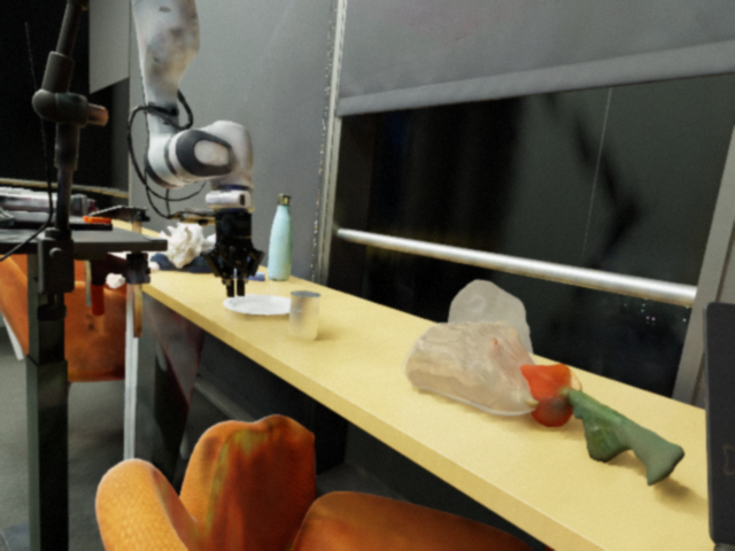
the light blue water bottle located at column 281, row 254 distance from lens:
130.1 centimeters
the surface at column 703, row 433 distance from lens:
58.7 centimeters
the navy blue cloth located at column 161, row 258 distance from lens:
128.4 centimeters
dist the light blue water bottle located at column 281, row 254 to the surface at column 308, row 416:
59.5 centimeters
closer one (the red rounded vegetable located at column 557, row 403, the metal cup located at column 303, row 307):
the red rounded vegetable
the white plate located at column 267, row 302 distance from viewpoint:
103.5 centimeters
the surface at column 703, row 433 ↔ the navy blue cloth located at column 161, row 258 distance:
131.2 centimeters
